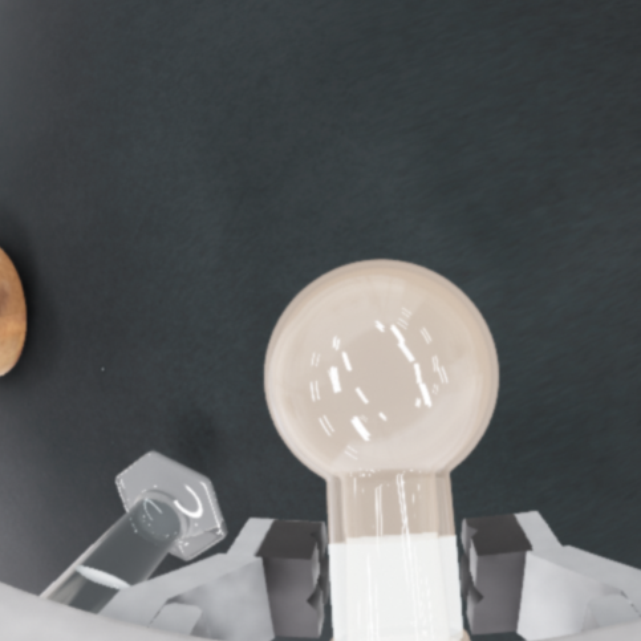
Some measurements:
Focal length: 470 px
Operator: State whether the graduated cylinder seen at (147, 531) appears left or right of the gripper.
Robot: left
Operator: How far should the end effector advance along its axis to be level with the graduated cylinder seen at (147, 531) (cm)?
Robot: Approximately 7.9 cm.
